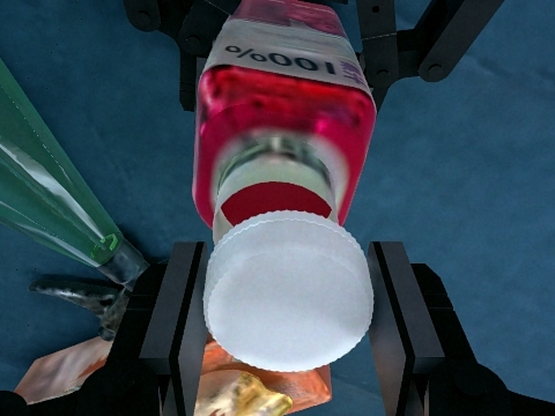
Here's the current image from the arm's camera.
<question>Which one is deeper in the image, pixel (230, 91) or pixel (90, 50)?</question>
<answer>pixel (90, 50)</answer>
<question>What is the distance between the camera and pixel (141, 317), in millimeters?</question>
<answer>101</answer>
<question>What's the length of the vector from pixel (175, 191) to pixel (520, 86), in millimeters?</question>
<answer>219</answer>
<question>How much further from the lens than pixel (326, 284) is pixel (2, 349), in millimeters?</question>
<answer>305</answer>
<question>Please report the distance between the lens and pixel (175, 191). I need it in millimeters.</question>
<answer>339</answer>
